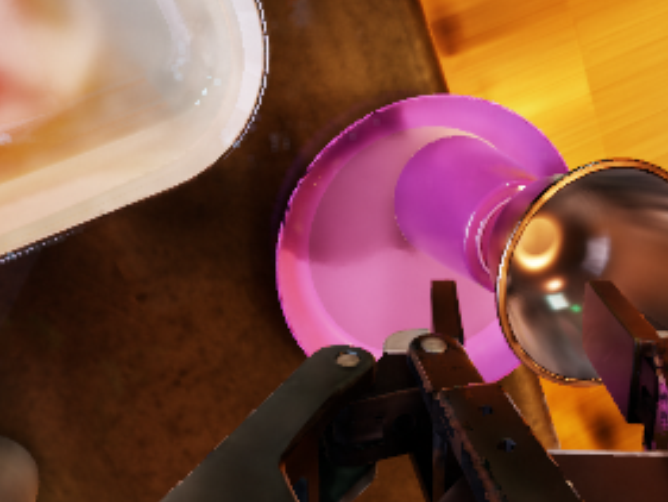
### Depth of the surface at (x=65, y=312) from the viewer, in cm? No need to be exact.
33

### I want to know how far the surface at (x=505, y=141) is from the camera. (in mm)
339

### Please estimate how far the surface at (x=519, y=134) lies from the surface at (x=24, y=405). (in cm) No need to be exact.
32

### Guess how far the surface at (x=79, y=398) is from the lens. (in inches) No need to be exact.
14

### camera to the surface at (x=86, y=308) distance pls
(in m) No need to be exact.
0.33

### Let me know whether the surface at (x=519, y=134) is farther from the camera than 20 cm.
Yes.

